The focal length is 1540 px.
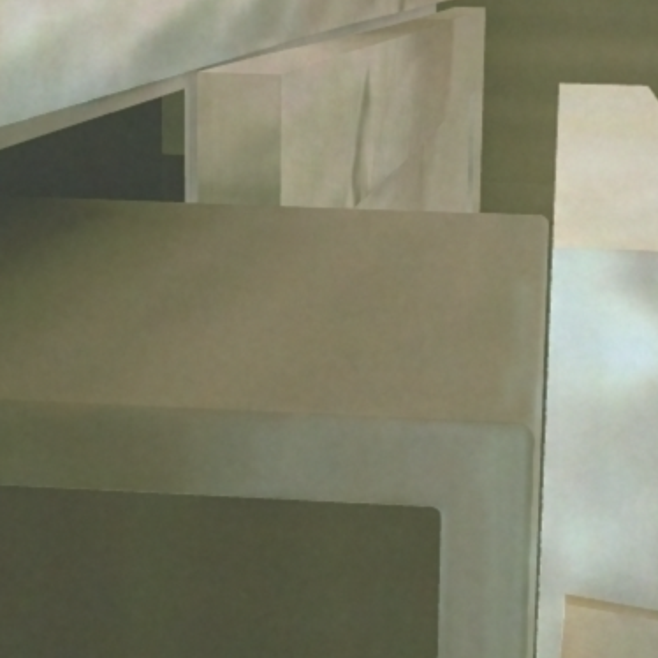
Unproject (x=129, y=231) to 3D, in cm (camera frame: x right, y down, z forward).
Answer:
(-3.6, -1.8, 28.1)

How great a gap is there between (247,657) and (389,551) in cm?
3.8

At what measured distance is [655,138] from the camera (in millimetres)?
214

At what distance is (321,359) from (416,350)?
1.3 cm

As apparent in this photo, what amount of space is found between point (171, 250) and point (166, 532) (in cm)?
7.8

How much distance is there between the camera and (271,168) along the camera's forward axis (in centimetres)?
32.9

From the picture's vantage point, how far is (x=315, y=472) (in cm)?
17.2

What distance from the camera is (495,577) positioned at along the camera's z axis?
0.172m

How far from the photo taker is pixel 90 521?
32.2 cm

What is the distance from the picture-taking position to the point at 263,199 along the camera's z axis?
33.1cm

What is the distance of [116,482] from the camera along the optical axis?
17.6 centimetres

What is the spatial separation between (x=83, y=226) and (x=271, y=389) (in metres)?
0.115

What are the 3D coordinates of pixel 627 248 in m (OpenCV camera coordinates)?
(0.025, -0.007, 0.128)

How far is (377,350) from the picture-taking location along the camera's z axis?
0.651ft

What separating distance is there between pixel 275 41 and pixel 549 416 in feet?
0.570

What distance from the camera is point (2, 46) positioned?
5.77 inches

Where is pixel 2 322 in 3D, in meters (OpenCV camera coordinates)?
(-0.044, -0.001, 0.212)
